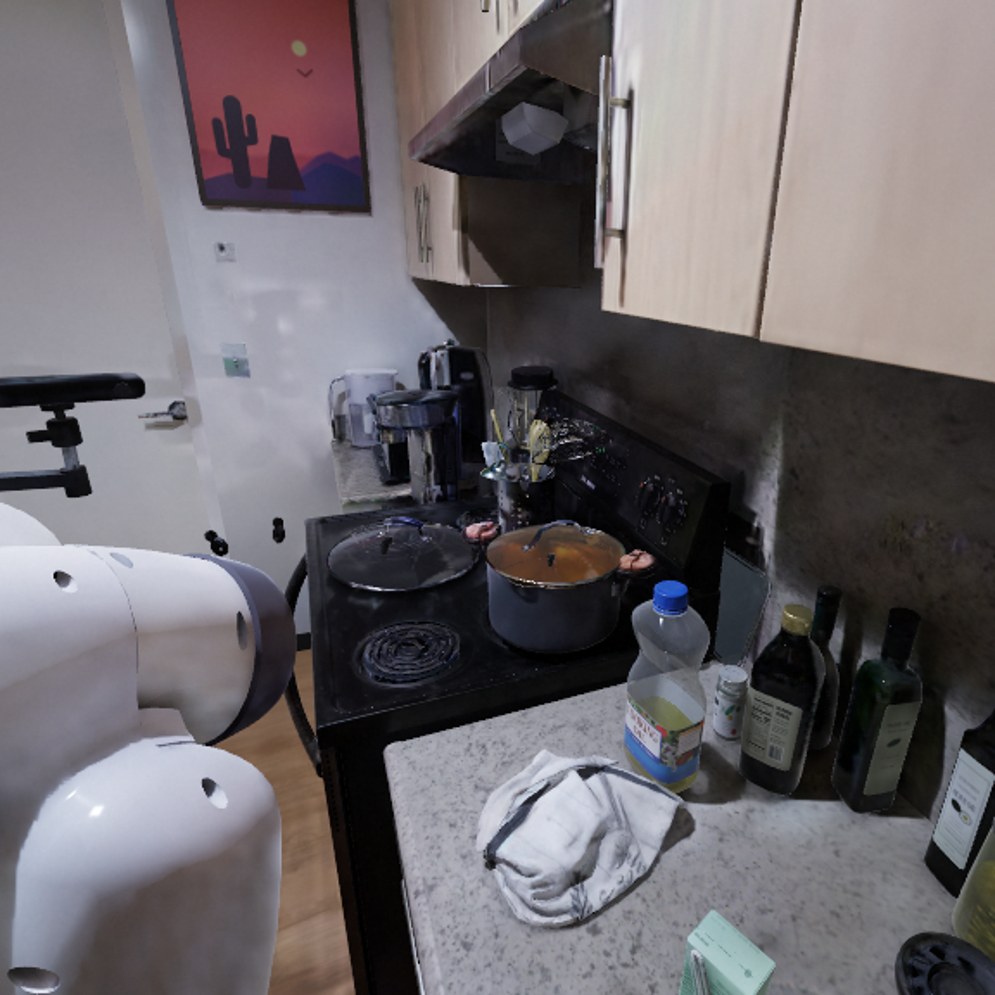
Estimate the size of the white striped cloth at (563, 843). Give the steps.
Physical span ≈ 21.3 cm
Edges: (522, 920), (609, 758)
Apparent span = √((609 - 522)² + (920 - 758)²) = 184 px
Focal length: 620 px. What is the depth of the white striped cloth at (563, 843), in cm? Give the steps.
Distance from the camera = focal length × physical span / apparent span = 620 × 21.3 / 184 = 71.8 cm
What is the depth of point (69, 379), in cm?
70.7
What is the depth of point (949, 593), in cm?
70.9
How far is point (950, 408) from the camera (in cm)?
68.1
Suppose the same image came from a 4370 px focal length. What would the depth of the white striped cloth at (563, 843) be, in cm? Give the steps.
Distance from the camera = focal length × physical span / apparent span = 4370 × 21.3 / 184 = 505.9 cm
